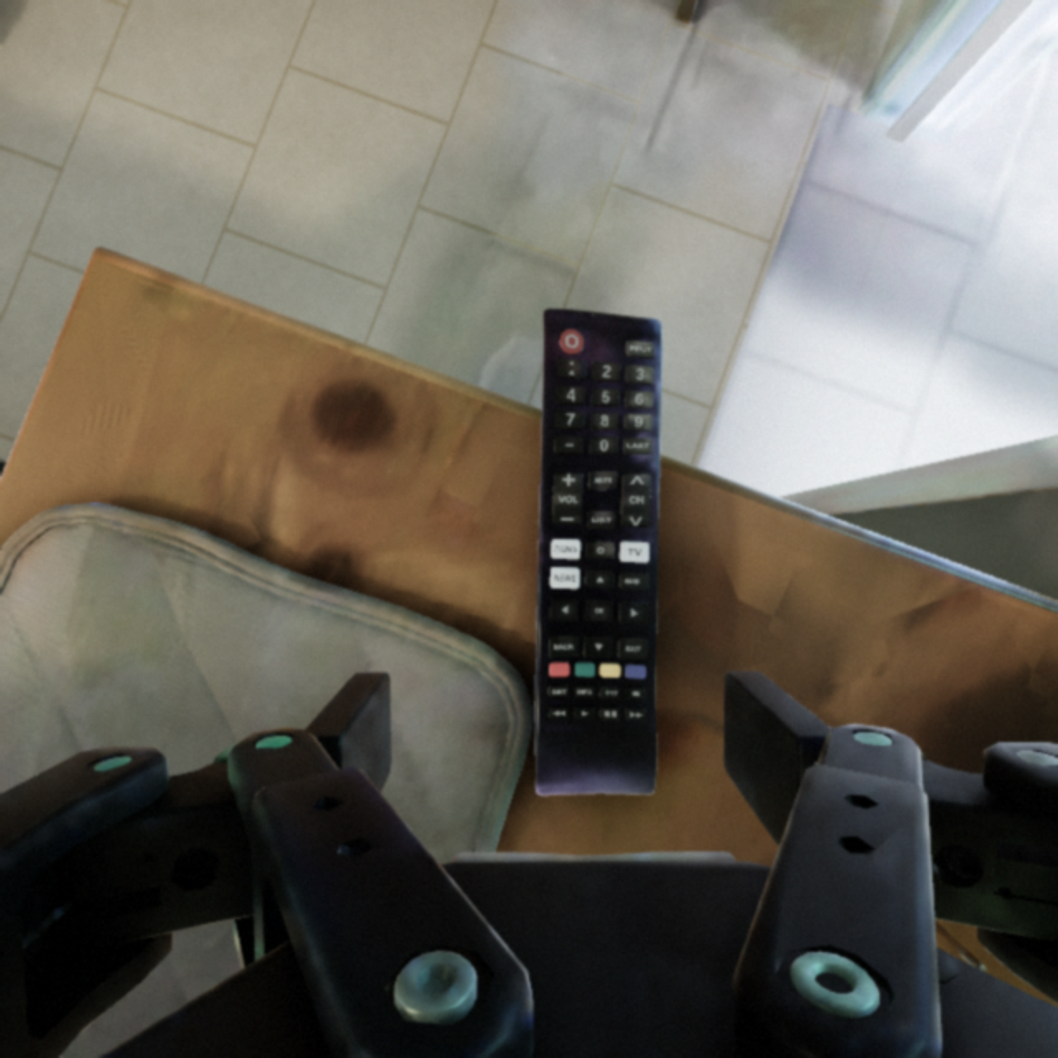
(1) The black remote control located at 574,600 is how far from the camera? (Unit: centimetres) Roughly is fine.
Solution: 23cm
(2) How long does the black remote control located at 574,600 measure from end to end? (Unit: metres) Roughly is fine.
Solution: 0.17m
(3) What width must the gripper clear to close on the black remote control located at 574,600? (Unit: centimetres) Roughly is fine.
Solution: 4cm
